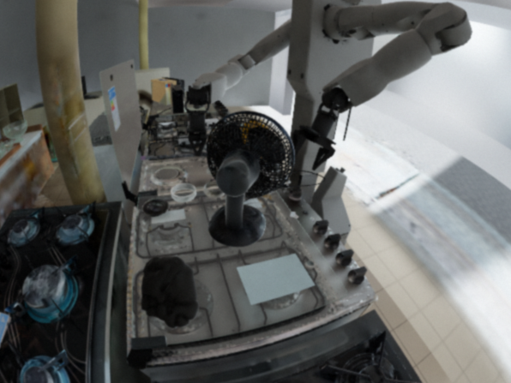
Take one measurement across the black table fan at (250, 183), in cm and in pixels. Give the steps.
Actual span ≈ 28.8 cm
Opposite edges: (250, 111), (250, 244)
Span in the image = 244 - 111 = 133 px
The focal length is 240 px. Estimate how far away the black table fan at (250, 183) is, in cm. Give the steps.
Depth = focal length · actual span / span in the image = 240 · 28.8 / 133 = 52.0 cm
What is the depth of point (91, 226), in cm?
60.4
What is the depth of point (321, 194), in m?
1.406
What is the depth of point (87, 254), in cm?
51.5
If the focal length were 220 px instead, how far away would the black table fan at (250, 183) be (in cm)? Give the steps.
Depth = focal length · actual span / span in the image = 220 · 28.8 / 133 = 47.6 cm
